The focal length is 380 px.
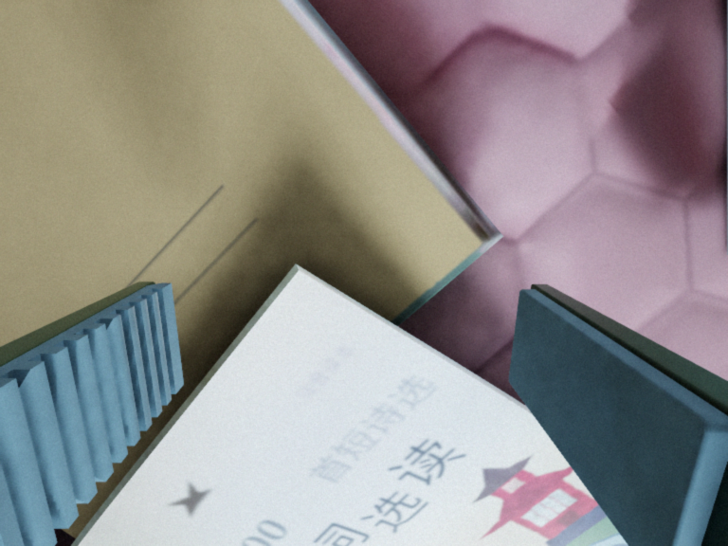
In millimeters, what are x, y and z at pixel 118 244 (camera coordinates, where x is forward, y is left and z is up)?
(116, 75, 9)

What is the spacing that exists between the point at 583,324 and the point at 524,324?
17 millimetres

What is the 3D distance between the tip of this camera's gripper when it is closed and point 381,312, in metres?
0.041

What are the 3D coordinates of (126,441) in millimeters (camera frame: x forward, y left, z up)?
(66, 42, -29)

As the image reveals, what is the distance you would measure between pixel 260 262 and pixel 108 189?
0.048 m

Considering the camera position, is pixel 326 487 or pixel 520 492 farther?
pixel 520 492

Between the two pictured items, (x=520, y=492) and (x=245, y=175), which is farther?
(x=520, y=492)

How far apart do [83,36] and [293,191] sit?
6.8cm

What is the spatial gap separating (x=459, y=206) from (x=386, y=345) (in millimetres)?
47

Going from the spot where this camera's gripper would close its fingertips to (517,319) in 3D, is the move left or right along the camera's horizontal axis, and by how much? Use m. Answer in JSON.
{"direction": "right", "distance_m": 0.038}

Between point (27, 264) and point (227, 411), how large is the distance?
7.6 cm

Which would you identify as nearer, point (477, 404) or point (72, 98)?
point (72, 98)

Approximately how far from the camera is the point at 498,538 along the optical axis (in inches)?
6.65

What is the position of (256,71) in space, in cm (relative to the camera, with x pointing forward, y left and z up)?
(10.5, 3.0, 5.6)

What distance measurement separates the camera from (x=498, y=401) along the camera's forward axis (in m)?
0.130

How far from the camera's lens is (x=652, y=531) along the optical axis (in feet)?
0.148

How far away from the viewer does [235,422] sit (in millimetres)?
115

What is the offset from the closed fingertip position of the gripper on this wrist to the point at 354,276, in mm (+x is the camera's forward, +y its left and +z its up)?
(37, -1, 13)

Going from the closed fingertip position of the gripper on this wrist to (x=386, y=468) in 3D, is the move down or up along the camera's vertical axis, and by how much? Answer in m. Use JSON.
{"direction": "down", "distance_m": 0.057}

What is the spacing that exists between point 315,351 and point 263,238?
0.038 meters

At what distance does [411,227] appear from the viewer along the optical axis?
0.116m

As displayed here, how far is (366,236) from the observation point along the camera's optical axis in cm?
11.7

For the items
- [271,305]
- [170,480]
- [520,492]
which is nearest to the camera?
[271,305]

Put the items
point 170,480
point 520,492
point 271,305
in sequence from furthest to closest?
point 520,492 → point 170,480 → point 271,305

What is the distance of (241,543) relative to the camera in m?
0.139

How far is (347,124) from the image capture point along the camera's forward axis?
0.356 feet

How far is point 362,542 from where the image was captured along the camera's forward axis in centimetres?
15.3
